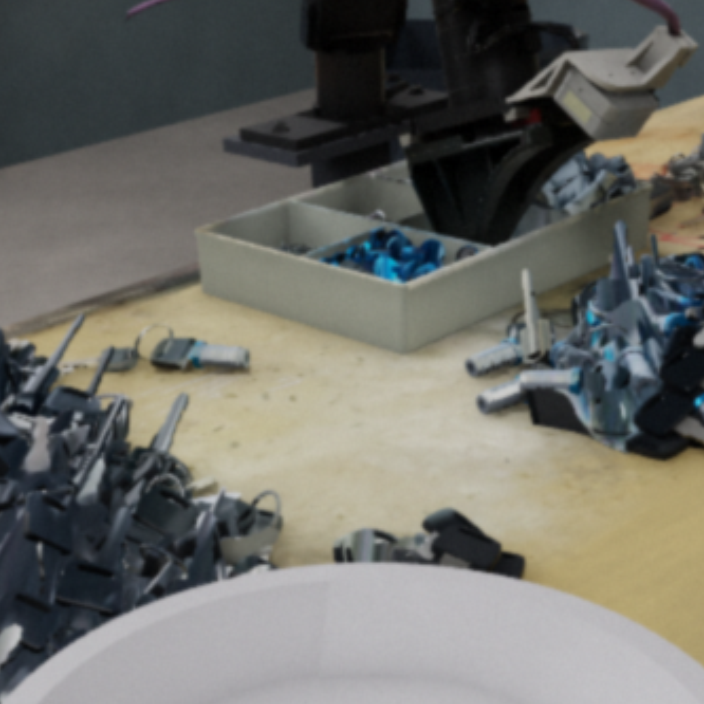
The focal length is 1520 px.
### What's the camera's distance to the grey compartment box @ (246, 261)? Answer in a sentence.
It's about 95.4 cm away.

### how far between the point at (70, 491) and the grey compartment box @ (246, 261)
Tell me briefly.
About 35.2 cm.

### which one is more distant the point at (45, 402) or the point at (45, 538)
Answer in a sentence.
The farther one is the point at (45, 402).

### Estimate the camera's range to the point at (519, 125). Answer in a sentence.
The camera is 89.1 cm from the point at (519, 125).

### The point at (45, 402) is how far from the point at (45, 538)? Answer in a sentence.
I'd say 13.5 cm.

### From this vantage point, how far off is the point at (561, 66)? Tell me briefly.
Estimated at 85.0 cm.

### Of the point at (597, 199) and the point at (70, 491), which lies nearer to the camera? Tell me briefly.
The point at (70, 491), by the look of it.

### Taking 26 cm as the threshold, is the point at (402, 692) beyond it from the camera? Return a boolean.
true

